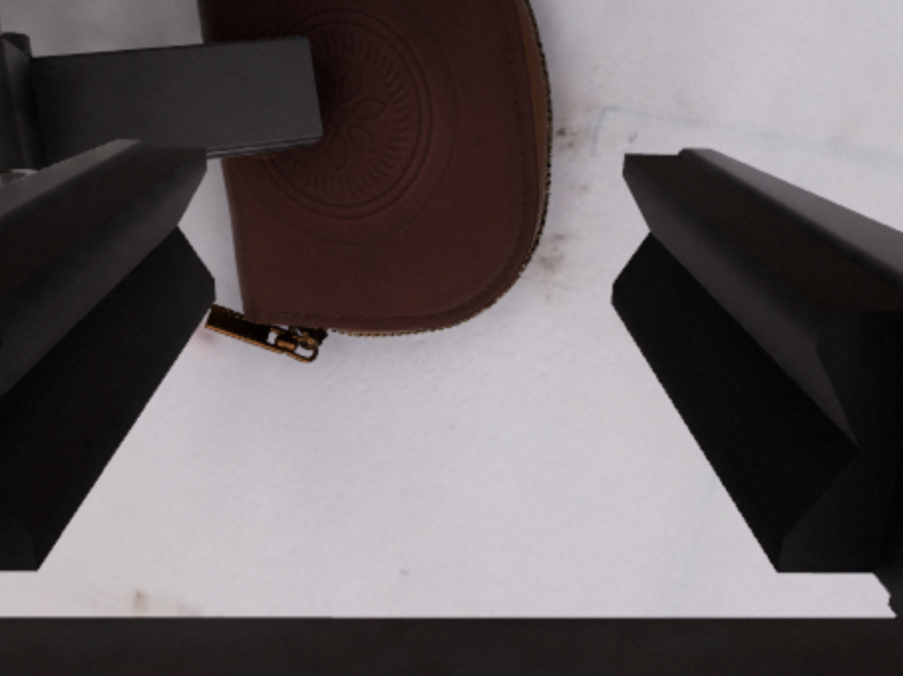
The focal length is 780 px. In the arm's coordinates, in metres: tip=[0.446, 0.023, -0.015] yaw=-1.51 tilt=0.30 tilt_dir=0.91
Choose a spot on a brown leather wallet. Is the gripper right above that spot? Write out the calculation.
Brown leather wallet: pixel (408, 197)
Spot straight below the gripper: (489, 190)
Offset right in the image ≈ -0.020 m
Offset up in the image ≈ -0.003 m
Image right, in the arm's axes = (cos(yaw), sin(yaw)) = (cos(-1.51), sin(-1.51)) = (0.061, -0.998)
Image up, in the arm's axes = (-sin(yaw), cos(yaw)) = (0.998, 0.061)
Move = offset right × image right + offset up × image up = -0.020 × (0.061, -0.998) + (-0.003) × (0.998, 0.061) = (-0.004, 0.020) m
Target = tip + move = (0.446, 0.023) + (-0.004, 0.020) = (0.442, 0.043) m
Distance to move = √((-0.004)² + 0.020²) = 0.02040 m
Lined up (within 0.02 m)? 0.02040 ≥ 0.02, so no
